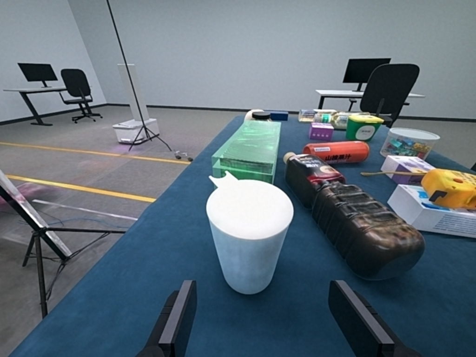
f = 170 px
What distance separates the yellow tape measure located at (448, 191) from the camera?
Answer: The yellow tape measure located at (448, 191) sits about 23.2 cm away.
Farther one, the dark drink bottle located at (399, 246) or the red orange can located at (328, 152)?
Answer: My answer is the red orange can.
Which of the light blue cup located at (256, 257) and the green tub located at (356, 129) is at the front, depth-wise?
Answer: That's the light blue cup.
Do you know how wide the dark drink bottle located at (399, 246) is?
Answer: 8.3 cm wide.
